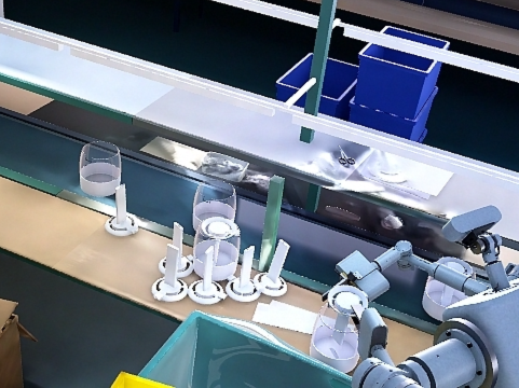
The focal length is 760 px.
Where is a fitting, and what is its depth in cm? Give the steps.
Location: (216, 225)
Endpoints: (203, 231), (235, 224)
Span in pixels = √((235 - 203)² + (231 - 224)²) = 33 px
Real span ≈ 11.3 cm
Depth = focal length × real span / span in pixels = 760 × 11.3 / 33 = 260.2 cm
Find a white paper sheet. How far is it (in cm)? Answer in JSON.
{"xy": [299, 319], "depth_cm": 246.8}
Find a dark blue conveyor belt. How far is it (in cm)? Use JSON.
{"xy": [26, 158], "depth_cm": 309.5}
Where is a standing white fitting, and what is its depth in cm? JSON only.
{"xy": [242, 287], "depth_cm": 253.5}
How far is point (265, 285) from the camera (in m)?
2.552
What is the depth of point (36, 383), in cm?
304.7
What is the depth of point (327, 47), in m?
2.467
